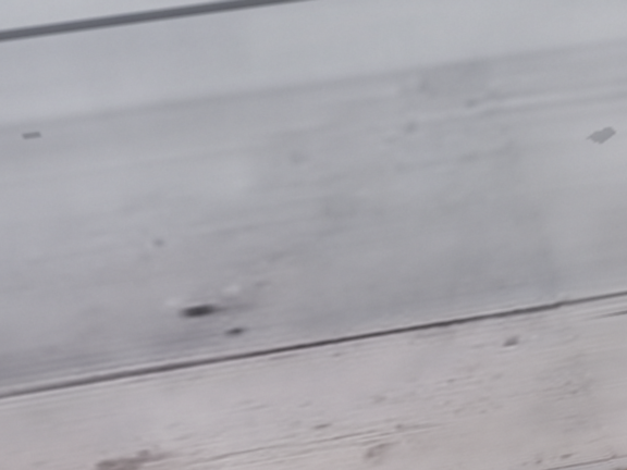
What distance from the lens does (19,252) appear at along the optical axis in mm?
127

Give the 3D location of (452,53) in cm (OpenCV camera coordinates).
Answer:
(2.2, -2.9, 10.9)

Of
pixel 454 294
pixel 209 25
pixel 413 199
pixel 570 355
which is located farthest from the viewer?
pixel 570 355

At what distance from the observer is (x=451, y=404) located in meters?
0.198

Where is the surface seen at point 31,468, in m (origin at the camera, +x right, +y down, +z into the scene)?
(-0.076, 0.063, 0.187)

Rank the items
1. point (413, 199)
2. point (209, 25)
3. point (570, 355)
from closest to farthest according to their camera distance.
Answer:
point (209, 25)
point (413, 199)
point (570, 355)

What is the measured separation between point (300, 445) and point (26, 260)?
0.105m

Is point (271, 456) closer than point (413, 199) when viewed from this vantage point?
No

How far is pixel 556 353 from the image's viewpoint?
18.5cm

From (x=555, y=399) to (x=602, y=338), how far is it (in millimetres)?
32

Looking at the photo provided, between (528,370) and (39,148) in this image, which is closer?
(39,148)

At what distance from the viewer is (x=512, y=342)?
178 mm

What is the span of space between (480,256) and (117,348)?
8.2 cm

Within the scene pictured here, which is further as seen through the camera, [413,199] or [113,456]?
[113,456]

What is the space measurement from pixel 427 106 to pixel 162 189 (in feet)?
0.156

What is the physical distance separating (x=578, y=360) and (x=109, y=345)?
0.124 m

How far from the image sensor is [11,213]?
4.71 inches

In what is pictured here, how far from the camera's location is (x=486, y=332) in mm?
172

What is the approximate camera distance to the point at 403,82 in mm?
112

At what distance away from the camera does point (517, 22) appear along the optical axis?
10.7 cm

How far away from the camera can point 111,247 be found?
0.425 feet

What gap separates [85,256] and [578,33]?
0.309 feet

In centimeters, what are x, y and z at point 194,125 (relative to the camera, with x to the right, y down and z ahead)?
(-1.9, -1.8, 11.2)
